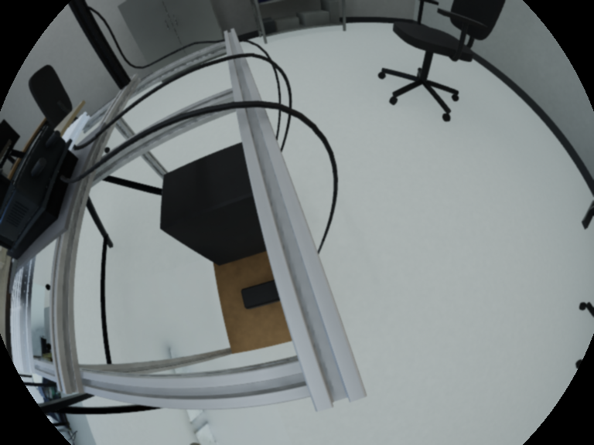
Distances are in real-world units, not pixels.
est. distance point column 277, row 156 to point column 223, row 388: 0.127 m.
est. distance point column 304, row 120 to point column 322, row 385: 0.142 m.
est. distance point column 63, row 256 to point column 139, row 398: 0.139 m.
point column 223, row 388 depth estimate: 0.087 m.
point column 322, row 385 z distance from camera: 0.064 m.
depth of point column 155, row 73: 0.288 m.
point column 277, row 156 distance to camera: 0.111 m.
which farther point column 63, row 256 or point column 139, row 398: Point column 63, row 256.
